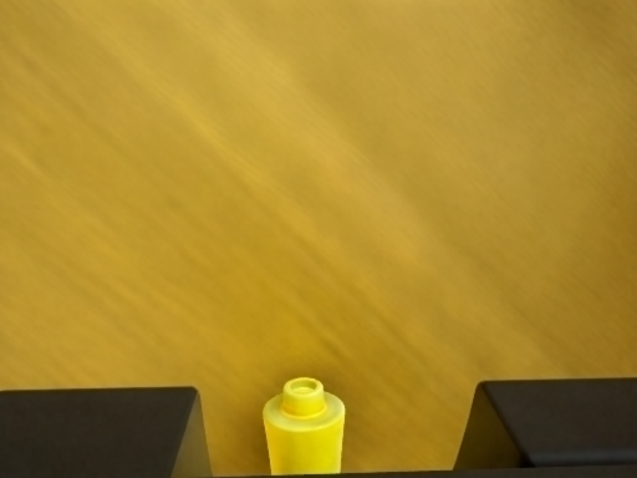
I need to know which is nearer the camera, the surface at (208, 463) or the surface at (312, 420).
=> surface at (208, 463)
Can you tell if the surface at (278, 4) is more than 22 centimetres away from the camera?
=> No.
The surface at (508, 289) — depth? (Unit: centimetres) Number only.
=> 15.1
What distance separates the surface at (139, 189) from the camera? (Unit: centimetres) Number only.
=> 14.0
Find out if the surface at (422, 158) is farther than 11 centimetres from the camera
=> Yes.
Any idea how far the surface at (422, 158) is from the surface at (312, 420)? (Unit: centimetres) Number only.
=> 6.6
